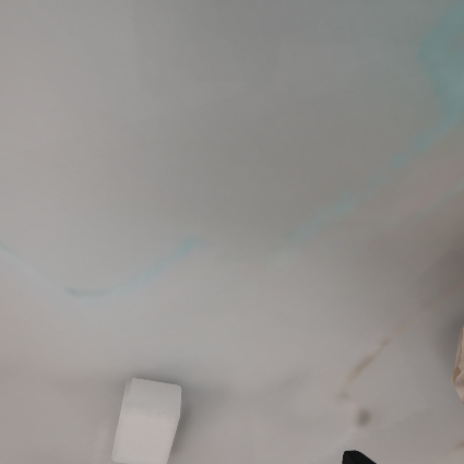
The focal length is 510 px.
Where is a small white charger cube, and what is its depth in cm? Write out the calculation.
Location: (159, 416)
Opposite edges: (119, 418), (176, 428)
Apparent span = √((176 − 119)² + (428 − 418)²) = 58 px
Physical span ≈ 3.3 cm
Distance from the camera = focal length × physical span ÷ apparent span = 510 × 3.3 ÷ 58 = 29.0 cm
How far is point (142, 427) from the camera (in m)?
0.289
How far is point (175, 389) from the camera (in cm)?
29.6
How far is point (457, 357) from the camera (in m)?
0.245
